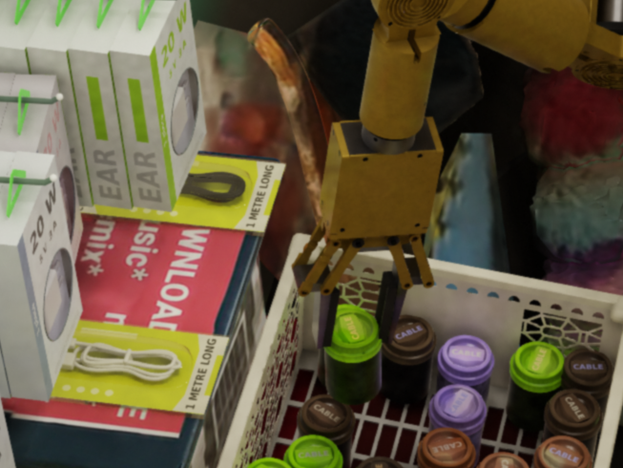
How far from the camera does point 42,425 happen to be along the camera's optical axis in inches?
87.35

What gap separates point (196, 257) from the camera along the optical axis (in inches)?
92.23

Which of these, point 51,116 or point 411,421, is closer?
point 51,116

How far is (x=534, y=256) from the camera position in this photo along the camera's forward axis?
3391 mm

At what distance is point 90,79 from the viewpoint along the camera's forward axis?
213.4 cm

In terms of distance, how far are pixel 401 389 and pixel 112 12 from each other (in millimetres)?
539

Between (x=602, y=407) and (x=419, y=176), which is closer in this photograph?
(x=419, y=176)

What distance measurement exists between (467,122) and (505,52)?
5.924 feet

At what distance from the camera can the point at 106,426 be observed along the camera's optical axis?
221.3 cm

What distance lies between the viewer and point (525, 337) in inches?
144.19

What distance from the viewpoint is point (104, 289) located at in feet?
7.621

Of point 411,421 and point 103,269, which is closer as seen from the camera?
point 103,269

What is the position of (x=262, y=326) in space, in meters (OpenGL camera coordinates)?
(-0.045, -0.085, -2.559)

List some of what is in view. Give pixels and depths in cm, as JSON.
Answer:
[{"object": "white basket", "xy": [462, 308], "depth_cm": 248.5}, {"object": "green tube", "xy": [363, 360], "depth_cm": 232.1}, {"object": "hanging white charger box", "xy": [20, 250], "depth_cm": 197.9}]

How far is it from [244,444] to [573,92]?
0.960m

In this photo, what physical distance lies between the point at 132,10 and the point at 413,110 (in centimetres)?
23.3

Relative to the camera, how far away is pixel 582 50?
2.211 meters

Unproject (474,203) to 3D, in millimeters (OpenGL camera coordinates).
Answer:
(179, 33, -3030)
